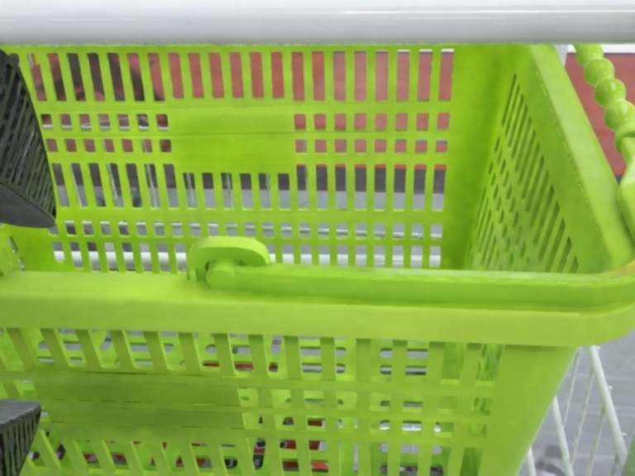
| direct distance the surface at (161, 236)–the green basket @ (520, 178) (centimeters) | 24 |
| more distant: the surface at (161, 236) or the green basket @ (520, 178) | surface at (161, 236) |
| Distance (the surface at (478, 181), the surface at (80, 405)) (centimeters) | 27 |
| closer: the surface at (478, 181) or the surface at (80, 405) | surface at (80, 405) |
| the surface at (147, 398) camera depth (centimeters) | 28 |
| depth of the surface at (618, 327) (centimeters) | 22 |
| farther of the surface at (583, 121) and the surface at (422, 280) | surface at (583, 121) |
